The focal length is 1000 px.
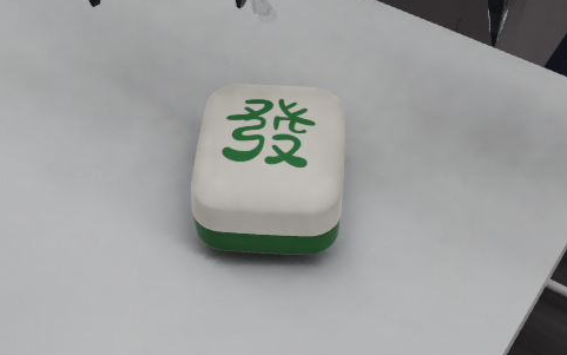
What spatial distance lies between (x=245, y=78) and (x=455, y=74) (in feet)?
0.486

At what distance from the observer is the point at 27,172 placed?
2.095 feet

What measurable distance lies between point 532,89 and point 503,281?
17.1 cm

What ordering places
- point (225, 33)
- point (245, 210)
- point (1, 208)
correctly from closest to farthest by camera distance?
point (245, 210) → point (1, 208) → point (225, 33)

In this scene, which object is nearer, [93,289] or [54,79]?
[93,289]

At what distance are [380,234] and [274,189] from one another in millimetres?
88

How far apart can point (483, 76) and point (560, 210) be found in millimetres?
127

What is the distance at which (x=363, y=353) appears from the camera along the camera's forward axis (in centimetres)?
55.3

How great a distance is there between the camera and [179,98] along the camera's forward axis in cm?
68.5

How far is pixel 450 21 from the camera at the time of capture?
100.1 centimetres

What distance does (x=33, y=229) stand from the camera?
608mm

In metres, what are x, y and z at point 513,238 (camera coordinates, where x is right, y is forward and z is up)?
(0.140, 0.607, -0.037)

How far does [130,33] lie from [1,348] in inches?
10.62

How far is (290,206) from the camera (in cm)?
55.3

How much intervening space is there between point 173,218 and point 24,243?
0.295 feet

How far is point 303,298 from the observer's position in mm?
576

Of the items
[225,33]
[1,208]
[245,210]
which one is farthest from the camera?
[225,33]

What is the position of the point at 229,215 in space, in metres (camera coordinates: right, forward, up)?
(-0.030, 0.559, -0.021)

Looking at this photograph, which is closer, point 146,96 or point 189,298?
point 189,298

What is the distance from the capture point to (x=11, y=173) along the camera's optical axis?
0.638m

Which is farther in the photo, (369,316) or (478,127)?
(478,127)

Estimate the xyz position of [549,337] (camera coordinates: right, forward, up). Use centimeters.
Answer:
(35.7, 134.0, -21.5)

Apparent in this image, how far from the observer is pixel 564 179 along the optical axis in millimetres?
640
